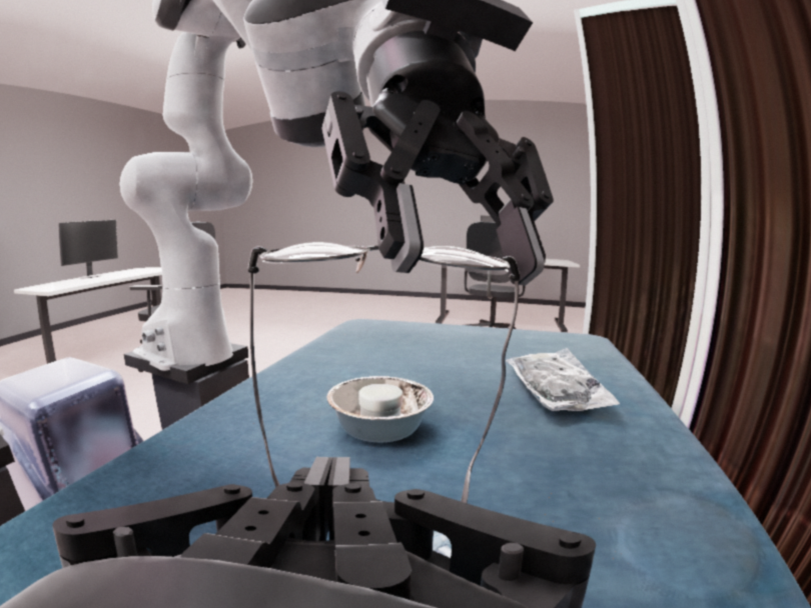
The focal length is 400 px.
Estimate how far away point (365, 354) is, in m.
0.80
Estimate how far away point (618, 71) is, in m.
0.83
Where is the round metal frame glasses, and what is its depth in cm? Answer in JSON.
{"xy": [324, 254], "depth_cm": 17.2}
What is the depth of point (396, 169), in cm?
17.7
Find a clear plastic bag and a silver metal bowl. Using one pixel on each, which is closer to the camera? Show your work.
Clear plastic bag: pixel (557, 378), depth ~ 56.7 cm
Silver metal bowl: pixel (349, 416), depth ~ 44.3 cm
Comparison: 44.3 < 56.7
Answer: silver metal bowl
